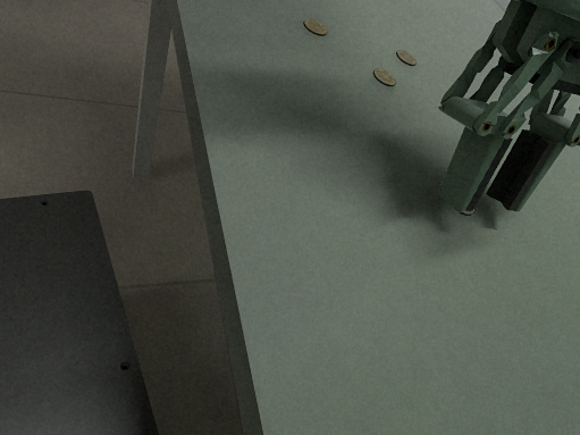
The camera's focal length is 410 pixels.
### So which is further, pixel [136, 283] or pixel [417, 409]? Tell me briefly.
Looks like pixel [136, 283].

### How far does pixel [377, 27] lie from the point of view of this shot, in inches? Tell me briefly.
Around 16.3 inches.

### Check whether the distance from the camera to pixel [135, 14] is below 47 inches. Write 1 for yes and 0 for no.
0

